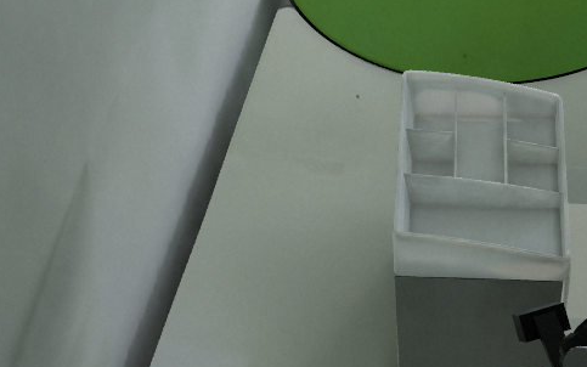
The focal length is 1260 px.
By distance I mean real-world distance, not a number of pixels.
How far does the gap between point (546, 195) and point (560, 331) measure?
0.559 ft

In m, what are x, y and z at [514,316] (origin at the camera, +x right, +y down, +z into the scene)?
(0.195, 0.117, 1.107)

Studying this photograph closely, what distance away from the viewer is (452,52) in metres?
1.678

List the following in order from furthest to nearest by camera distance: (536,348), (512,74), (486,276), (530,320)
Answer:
1. (512,74)
2. (536,348)
3. (486,276)
4. (530,320)

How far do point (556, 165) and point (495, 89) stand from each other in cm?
10.0

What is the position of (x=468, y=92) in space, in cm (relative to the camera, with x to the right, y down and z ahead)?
(18.1, -9.3, 129.0)

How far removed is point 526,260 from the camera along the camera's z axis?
1149 millimetres

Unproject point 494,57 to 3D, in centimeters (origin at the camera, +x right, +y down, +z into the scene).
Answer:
(26.7, -16.7, 166.6)

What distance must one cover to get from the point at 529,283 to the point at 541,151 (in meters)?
0.149

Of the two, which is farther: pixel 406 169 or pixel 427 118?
pixel 427 118

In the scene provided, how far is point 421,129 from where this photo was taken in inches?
51.42

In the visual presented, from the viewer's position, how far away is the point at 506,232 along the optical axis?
1207mm

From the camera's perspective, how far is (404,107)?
1.245 meters

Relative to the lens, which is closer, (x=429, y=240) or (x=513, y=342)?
(x=429, y=240)

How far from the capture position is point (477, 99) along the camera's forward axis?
129.5 cm

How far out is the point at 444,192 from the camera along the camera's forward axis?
1221 millimetres

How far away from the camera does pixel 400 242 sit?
1.147m

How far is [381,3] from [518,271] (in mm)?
688

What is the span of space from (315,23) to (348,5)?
2.28 inches

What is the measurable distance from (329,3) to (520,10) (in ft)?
0.873

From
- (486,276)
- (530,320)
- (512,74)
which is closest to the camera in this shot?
(530,320)

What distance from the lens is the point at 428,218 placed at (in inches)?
48.32

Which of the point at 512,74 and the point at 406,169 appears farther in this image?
the point at 512,74
